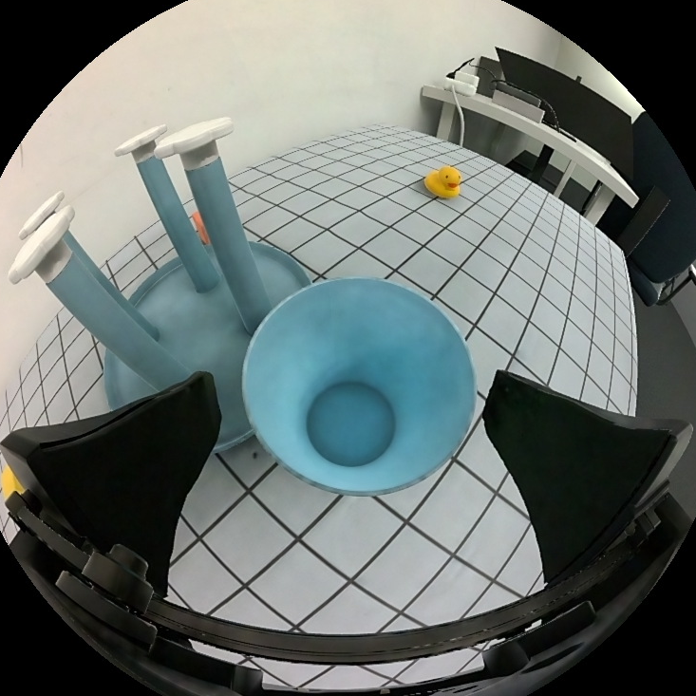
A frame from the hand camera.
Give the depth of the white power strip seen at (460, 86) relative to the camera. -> The camera is 38.5 cm from the white power strip seen at (460, 86).
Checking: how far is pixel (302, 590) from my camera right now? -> It's about 10.4 cm away.
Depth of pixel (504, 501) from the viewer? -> The camera is 13.0 cm from pixel (504, 501).
